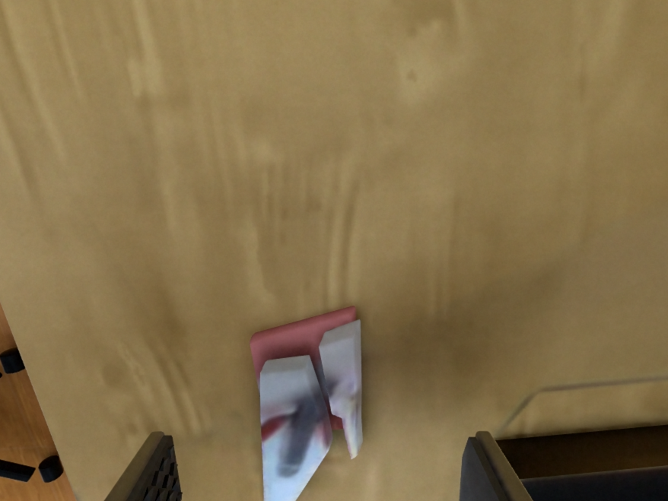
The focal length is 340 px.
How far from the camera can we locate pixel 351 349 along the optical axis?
0.367 ft

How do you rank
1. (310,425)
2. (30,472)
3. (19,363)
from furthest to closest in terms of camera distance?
(30,472), (19,363), (310,425)

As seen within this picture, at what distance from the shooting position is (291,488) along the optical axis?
0.431 ft

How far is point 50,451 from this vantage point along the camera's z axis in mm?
1050

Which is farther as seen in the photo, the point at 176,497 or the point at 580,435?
the point at 580,435

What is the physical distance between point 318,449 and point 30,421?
1351 millimetres

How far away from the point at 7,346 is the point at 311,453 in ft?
4.045

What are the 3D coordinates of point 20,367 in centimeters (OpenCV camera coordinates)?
(-85.5, 32.2, 91.5)

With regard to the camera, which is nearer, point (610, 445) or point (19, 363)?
point (610, 445)

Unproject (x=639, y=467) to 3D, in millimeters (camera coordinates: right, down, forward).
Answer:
(103, 74, 118)

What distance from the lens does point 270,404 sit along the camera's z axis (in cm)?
11.5

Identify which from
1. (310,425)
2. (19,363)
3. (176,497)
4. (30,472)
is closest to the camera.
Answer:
(176,497)

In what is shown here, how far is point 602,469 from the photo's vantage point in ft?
0.387

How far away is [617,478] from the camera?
0.388 ft

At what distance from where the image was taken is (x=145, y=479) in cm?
8.2

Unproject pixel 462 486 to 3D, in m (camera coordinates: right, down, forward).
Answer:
(0.037, 0.069, 0.101)

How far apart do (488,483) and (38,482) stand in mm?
1571

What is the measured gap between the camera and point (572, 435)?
13.2 cm

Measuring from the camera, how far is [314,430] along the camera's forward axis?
4.74 inches

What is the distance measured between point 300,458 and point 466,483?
2.29 inches

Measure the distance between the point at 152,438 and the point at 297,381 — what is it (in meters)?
0.043
